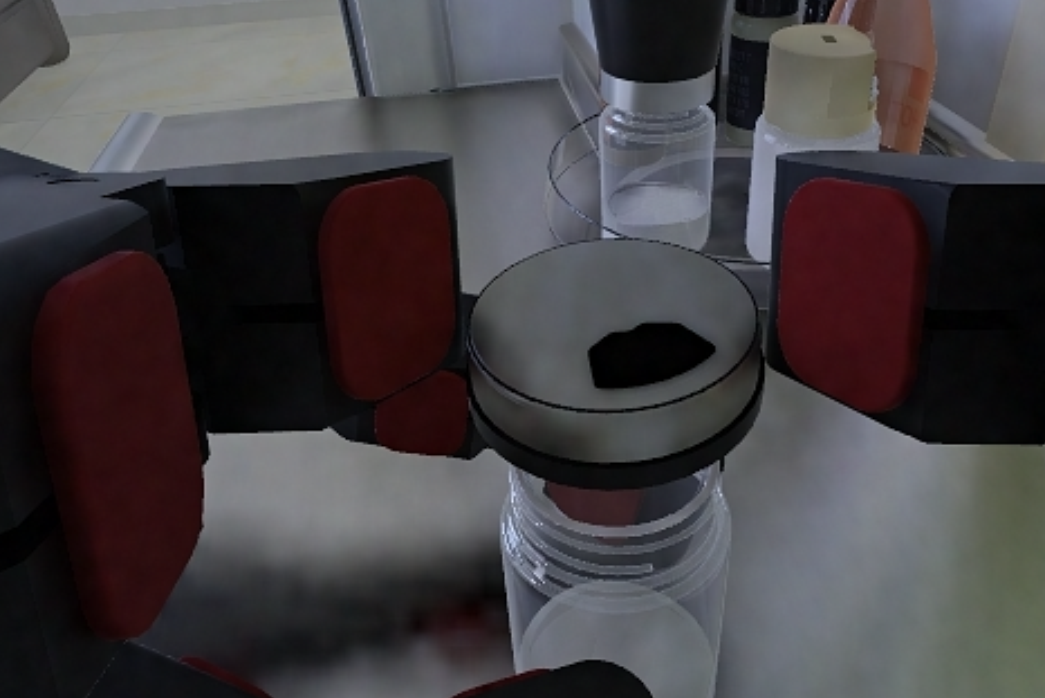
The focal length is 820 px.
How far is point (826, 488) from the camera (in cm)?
29.5
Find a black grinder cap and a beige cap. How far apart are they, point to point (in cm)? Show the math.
Black grinder cap: at (685, 3), depth ≈ 31.8 cm
Beige cap: at (837, 59), depth ≈ 31.9 cm
Gap in the image plane ≈ 6.3 cm
Depth gap = 31.9 − 31.8 = 0.1 cm
Distance = √(gap in the image plane² + depth gap²) = √(6.3² + 0.1²) = 6.3 cm
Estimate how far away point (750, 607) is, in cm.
25.6
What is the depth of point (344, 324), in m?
0.123
